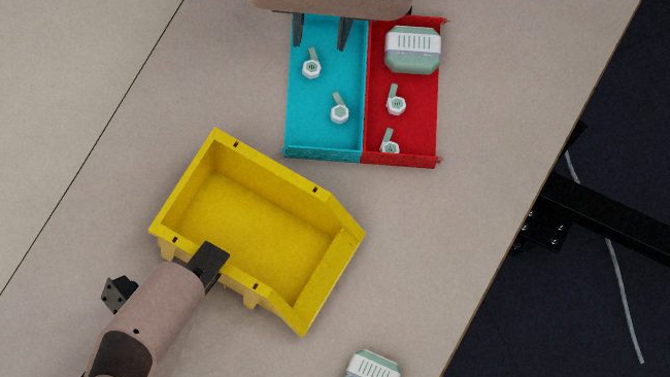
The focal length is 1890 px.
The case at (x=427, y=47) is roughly 0.2 ft across.
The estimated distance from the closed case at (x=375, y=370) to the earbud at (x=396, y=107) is 0.8 ft.
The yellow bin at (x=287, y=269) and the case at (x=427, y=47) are 0.8 ft apart.
